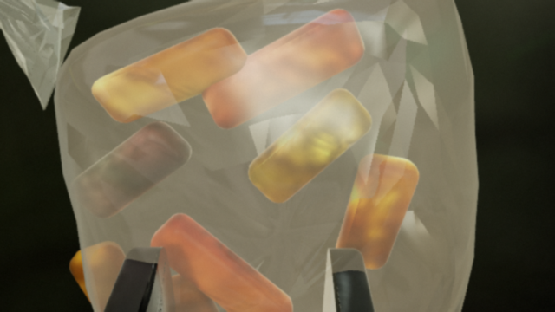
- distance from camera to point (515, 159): 0.170 m
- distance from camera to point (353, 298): 0.084 m
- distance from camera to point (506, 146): 0.168 m
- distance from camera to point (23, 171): 0.178 m
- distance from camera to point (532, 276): 0.188 m
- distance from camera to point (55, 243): 0.190 m
